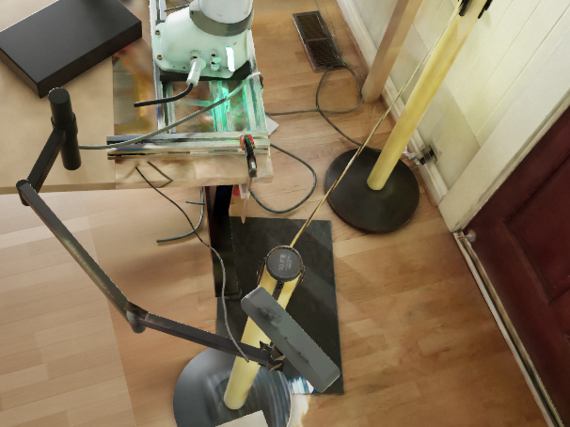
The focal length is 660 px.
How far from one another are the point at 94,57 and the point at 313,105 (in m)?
1.25

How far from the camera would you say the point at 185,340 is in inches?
81.33

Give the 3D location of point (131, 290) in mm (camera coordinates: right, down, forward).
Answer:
(-491, 245, 2115)

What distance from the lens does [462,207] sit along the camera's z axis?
90.55 inches

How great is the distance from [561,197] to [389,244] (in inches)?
25.21

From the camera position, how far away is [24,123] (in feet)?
4.58

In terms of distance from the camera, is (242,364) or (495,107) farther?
(495,107)

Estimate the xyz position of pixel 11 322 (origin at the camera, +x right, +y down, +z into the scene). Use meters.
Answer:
(-0.831, 0.330, 2.007)

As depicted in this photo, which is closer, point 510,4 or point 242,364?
point 242,364

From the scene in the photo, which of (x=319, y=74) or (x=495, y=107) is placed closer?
(x=495, y=107)

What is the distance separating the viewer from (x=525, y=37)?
1842mm

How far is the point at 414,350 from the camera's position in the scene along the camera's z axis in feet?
7.13

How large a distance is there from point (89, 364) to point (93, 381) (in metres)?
0.05

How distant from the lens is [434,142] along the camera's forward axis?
241.9 cm

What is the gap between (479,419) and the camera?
2097mm

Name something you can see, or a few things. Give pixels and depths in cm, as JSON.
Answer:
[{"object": "flat case", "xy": [75, 36], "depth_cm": 146.0}, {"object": "yellow barrier post", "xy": [380, 202], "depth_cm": 235.8}]

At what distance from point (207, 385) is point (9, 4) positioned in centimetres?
116.1

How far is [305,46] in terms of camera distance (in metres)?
2.73
